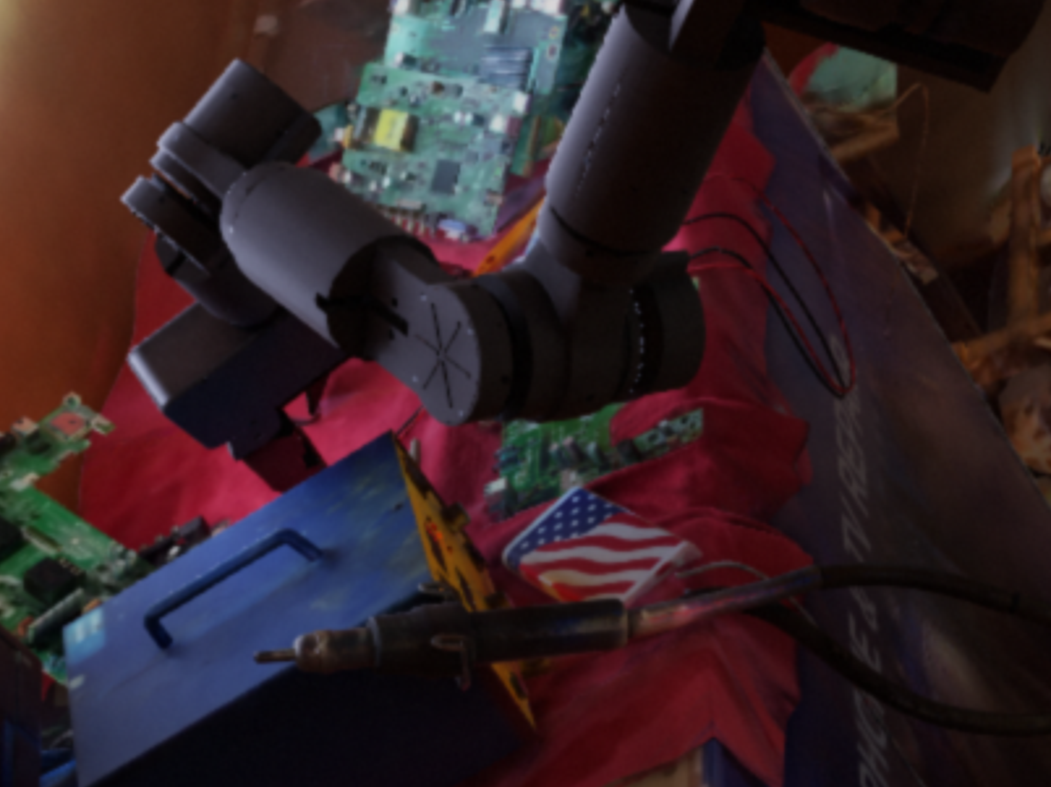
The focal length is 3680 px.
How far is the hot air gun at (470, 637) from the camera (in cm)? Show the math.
True span ≈ 21.9 cm
Opposite edges: (253, 656), (627, 625)
Span in the image = √((627 - 253)² + (656 - 625)²) = 375 px
Distance = focal length · true span / span in the image = 3680 · 21.9 / 375 = 214.9 cm
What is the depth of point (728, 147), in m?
2.726
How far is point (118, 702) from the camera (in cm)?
224.2
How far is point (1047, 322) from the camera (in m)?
3.320
